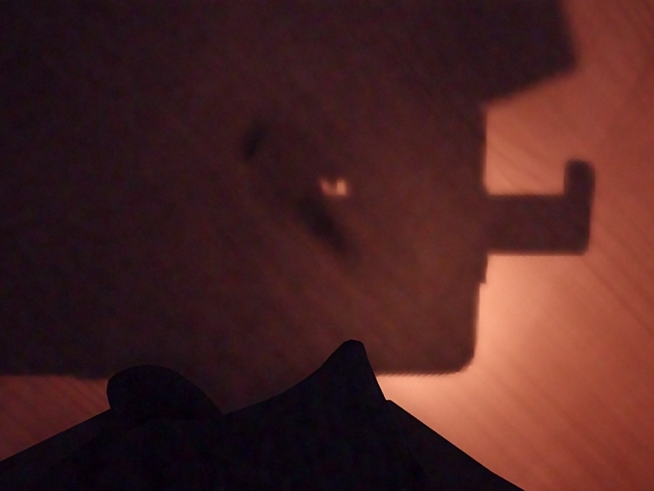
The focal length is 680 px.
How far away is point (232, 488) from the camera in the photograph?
0.323ft

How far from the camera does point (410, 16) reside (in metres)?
0.15

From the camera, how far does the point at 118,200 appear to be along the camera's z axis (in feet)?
0.51

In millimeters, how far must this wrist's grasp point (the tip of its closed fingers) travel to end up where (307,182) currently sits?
56

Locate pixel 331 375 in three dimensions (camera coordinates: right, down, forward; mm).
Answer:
(1, 19, 97)

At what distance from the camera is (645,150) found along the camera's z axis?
0.506 feet

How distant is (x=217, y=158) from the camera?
155 millimetres

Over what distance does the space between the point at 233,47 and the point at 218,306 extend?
0.06m

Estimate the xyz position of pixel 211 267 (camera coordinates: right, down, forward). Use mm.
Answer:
(-27, 5, 160)

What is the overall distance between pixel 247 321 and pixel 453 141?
64mm

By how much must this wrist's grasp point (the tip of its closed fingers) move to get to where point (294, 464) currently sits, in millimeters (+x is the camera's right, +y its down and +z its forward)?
(9, -6, -40)

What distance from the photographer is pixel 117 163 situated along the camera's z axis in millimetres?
155

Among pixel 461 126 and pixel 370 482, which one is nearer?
pixel 370 482

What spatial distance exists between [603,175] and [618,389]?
53mm

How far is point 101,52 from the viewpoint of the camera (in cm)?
15.0

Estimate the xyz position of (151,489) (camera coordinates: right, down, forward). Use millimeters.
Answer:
(-28, 39, 109)

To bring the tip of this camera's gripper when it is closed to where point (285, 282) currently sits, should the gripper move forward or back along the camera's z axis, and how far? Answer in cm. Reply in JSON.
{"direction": "forward", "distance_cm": 2.6}

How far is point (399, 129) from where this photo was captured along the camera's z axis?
0.15m

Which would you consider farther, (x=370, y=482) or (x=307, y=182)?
(x=307, y=182)

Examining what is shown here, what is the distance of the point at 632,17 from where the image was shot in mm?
148

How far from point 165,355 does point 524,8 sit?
0.12 metres

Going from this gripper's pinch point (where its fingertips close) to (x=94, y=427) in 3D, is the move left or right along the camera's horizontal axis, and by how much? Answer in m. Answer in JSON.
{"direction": "left", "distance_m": 0.027}

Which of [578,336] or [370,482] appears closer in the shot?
[370,482]

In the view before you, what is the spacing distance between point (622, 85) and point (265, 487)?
0.12m

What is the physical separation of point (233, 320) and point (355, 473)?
0.243 feet
